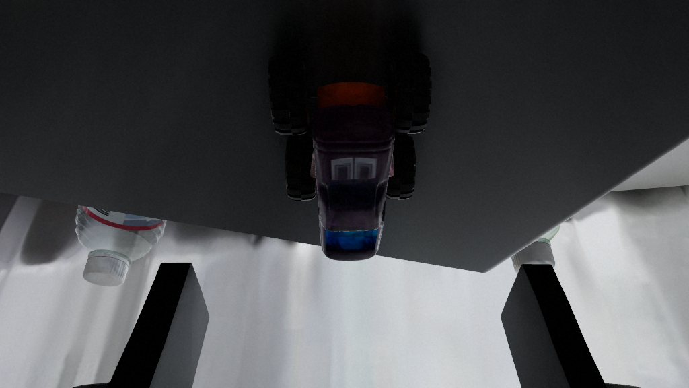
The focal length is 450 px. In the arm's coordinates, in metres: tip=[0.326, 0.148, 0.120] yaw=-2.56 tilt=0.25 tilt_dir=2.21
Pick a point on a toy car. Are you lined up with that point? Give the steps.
Toy car: pixel (365, 164)
Going straight down, the gripper lands at: (351, 148)
Offset right in the picture ≈ 0.004 m
Offset up in the picture ≈ -0.006 m
Picture right, in the arm's axes = (cos(yaw), sin(yaw)) = (cos(-2.56), sin(-2.56)) = (-0.836, -0.549)
Picture up, in the arm's axes = (-sin(yaw), cos(yaw)) = (0.549, -0.836)
Move = offset right * picture right + offset up * picture up = 0.004 * (-0.836, -0.549) + (-0.006) * (0.549, -0.836) = (-0.007, 0.003) m
Goal = tip + move = (0.326, 0.148) + (-0.007, 0.003) = (0.319, 0.151) m
Distance to move = sqrt((-0.007)^2 + 0.003^2) = 0.008 m
Lined up (within 0.02 m)? 0.008 < 0.02, so yes
